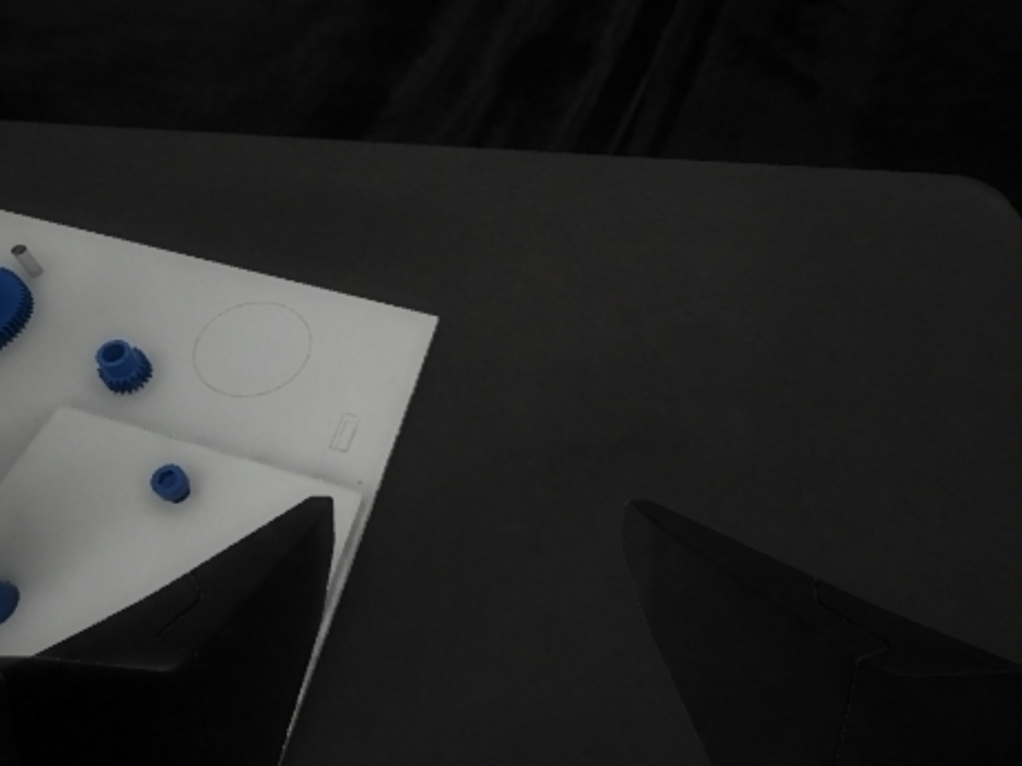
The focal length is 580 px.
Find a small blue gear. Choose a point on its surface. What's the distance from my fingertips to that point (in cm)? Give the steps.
Where the fingertips would meet: at (478, 526), depth ≈ 10.8 cm
Small blue gear: at (122, 365), depth ≈ 27.7 cm
Forward = object depth - fingertip depth = 27.7 - 10.8 = 16.9 cm
Right of the fingertips ≈ -15.6 cm
Down from the fingertips ≈ -2.4 cm
Distance = √(forward² + right² + down²) = √(16.9² + (-15.6)² + (-2.4)²) = 23.1 cm
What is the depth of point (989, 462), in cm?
28.7
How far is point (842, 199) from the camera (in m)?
0.399
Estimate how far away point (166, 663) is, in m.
0.053
